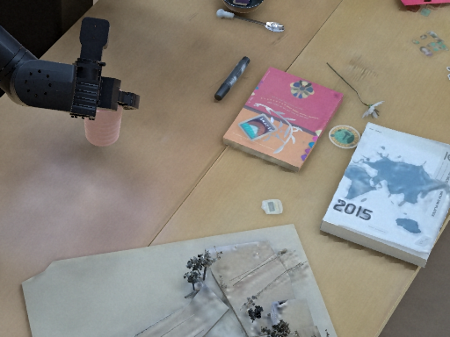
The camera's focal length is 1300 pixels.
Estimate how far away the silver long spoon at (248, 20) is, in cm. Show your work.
Actual span: about 15.2 cm
Opposite edges: (216, 12), (284, 29)
Apparent span = sqrt((284 - 216)^2 + (29 - 12)^2) = 70 px
Distance from the camera = focal length * actual span / apparent span = 1300 * 15.2 / 70 = 282.3 cm
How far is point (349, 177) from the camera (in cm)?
245.8
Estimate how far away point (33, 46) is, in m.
2.82
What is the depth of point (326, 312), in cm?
228.4
